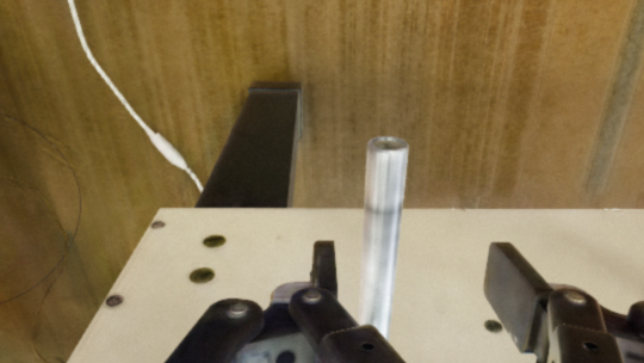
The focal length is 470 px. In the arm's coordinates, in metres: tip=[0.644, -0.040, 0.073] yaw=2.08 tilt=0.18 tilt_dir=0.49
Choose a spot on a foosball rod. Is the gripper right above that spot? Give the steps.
Foosball rod: at (390, 179)
Where the gripper would land: (400, 225)
Gap right in the picture: about -0.007 m
Gap up in the picture: about 0.023 m
Picture right, in the arm's axes = (cos(yaw), sin(yaw)) = (cos(2.08), sin(2.08)) = (-0.487, 0.873)
Picture up, in the arm's axes = (-sin(yaw), cos(yaw)) = (-0.873, -0.487)
Move = gap right * picture right + gap up * picture up = -0.007 * (-0.487, 0.873) + 0.023 * (-0.873, -0.487) = (-0.017, -0.017) m
New position = tip + move = (0.644, -0.040) + (-0.017, -0.017) = (0.627, -0.057) m
Distance to move = sqrt((-0.017)^2 + (-0.017)^2) = 0.024 m
Lined up (within 0.02 m)? 0.024 >= 0.02, so no
